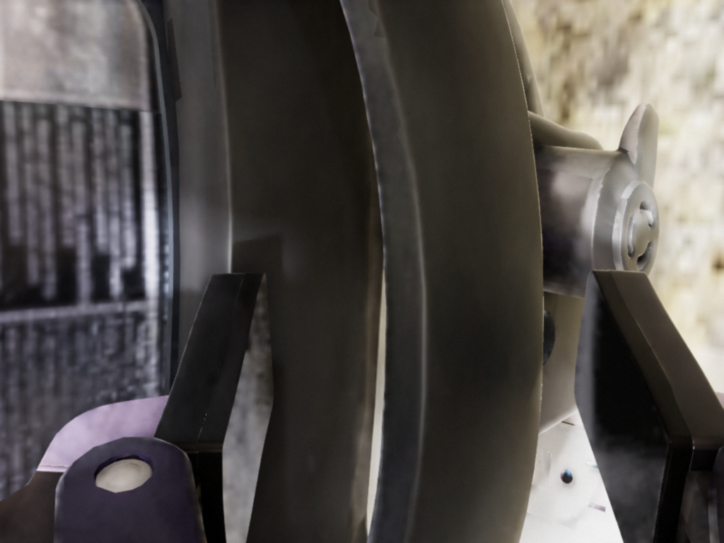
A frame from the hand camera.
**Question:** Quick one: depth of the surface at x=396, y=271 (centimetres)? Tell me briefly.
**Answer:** In this image, the depth of the surface at x=396, y=271 is roughly 10.6 centimetres.

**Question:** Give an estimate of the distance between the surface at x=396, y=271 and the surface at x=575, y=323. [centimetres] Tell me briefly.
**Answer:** The Euclidean distance from the surface at x=396, y=271 to the surface at x=575, y=323 measures 11.3 centimetres.

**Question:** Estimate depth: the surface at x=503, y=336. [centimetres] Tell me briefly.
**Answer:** The estimated depth of the surface at x=503, y=336 from the camera is 11.3 centimetres.

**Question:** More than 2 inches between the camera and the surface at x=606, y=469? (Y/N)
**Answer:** Y

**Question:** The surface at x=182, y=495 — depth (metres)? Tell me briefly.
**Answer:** From the viewpoint of this photo, the surface at x=182, y=495 is 0.070 metres away.

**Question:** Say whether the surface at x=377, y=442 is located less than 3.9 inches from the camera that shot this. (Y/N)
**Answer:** N

